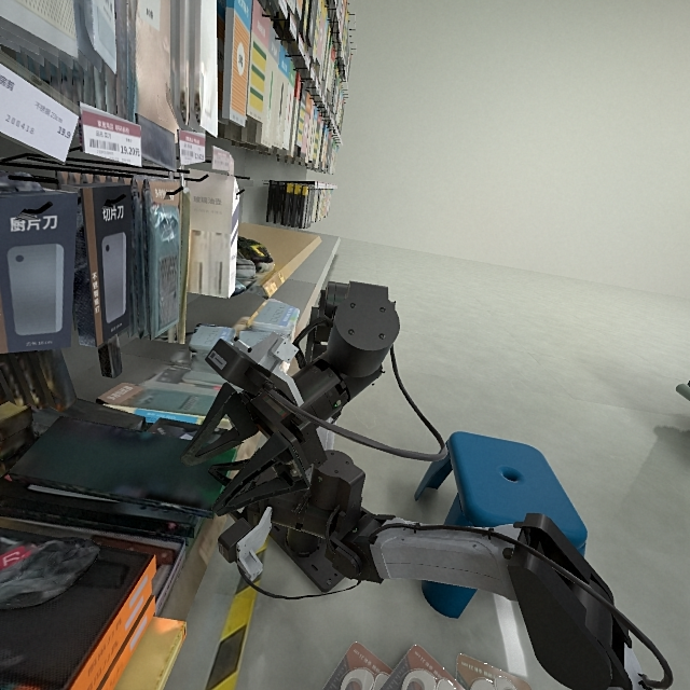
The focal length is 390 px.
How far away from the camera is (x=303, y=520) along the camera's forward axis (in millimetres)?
558

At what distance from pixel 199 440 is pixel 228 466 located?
0.799 feet

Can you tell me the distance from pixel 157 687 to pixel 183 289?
1.915 ft

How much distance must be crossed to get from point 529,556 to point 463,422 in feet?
3.127

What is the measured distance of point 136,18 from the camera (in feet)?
1.713

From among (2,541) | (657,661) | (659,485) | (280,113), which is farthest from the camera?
(280,113)

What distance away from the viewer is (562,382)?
177.8 cm

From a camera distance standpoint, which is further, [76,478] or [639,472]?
[639,472]

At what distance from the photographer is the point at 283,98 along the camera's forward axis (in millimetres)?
1299

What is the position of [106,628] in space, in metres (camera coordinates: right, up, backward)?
(-0.211, -0.250, -0.344)

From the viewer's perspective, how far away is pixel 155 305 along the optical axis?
2.116ft

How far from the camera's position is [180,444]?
2.068ft

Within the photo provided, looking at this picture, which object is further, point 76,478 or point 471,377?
point 471,377

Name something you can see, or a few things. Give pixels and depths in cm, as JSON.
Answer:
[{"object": "boxed knife", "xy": [114, 666], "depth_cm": 36.8}]

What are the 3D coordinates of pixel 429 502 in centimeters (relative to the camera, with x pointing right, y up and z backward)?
(20.2, -37.6, -92.8)

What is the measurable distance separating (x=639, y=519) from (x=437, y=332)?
129.0 centimetres

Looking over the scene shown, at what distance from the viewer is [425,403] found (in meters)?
1.378

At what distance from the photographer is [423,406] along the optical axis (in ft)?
4.441
